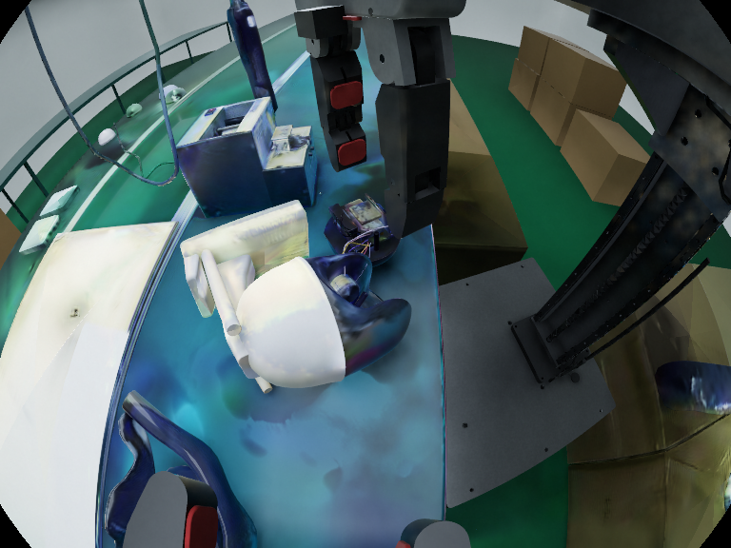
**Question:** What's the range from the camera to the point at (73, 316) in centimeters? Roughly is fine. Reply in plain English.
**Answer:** Depth: 33cm.

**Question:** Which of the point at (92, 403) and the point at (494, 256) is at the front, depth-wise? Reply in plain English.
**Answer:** That's the point at (92, 403).

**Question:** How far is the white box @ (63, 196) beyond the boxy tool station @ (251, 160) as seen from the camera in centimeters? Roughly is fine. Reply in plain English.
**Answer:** The white box @ (63, 196) is 18cm farther back.

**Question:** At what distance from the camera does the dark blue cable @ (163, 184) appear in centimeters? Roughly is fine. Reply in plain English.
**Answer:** I'd say 37cm.

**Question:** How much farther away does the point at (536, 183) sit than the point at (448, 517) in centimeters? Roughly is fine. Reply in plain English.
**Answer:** by 95cm

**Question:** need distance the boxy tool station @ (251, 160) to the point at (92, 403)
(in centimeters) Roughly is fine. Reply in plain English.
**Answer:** 42cm or so.

